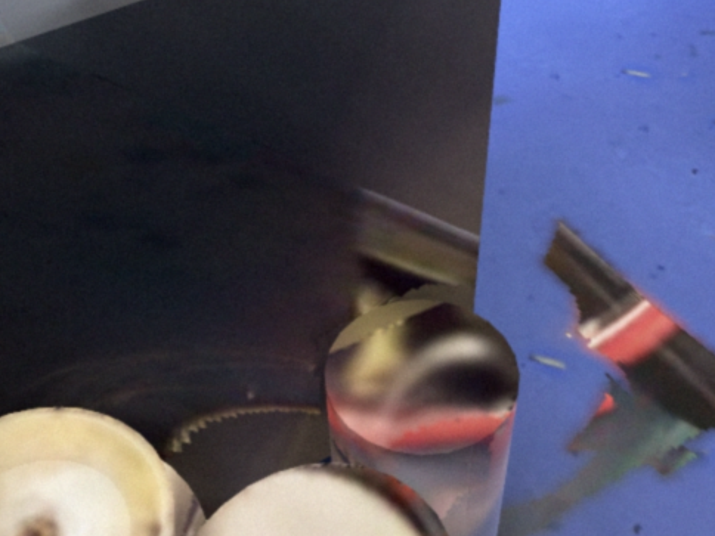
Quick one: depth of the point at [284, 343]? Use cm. It's about 18.7 cm away.
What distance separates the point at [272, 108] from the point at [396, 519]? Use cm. 6.5 cm or so.
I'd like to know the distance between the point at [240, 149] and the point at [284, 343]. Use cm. My estimate is 4.8 cm.
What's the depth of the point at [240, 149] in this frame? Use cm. Somewhere near 15.1 cm.
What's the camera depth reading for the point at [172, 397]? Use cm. It's about 17.9 cm away.
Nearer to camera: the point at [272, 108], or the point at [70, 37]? That's the point at [70, 37].
